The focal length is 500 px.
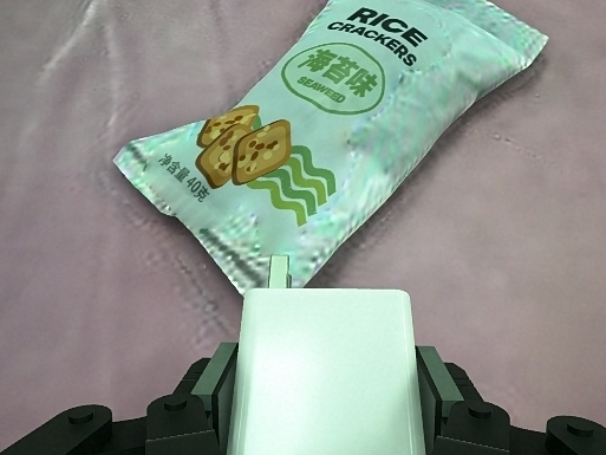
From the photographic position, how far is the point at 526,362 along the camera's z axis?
22.9 cm

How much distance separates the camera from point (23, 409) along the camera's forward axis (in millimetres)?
231

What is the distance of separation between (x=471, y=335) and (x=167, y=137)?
0.585 feet

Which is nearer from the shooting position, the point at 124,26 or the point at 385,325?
the point at 385,325

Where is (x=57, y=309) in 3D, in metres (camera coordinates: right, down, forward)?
(-0.120, 0.040, 0.245)

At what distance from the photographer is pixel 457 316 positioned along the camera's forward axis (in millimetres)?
237

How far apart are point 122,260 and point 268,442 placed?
15.6cm

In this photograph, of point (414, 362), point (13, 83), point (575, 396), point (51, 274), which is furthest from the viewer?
point (13, 83)

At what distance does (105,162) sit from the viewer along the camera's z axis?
10.62 inches

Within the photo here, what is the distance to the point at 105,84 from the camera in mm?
285

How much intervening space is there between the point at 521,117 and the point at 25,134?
27.0 centimetres

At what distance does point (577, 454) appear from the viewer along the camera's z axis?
0.09m

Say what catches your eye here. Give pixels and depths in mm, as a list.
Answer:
- white snack bag (320, 150): 229 mm

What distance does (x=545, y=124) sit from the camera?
267 millimetres

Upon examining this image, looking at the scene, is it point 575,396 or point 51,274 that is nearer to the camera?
point 575,396

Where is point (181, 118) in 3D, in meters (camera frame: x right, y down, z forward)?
(-0.067, -0.060, 0.276)

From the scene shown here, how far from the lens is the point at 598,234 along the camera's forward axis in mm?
247

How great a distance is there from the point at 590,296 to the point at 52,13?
13.17 inches
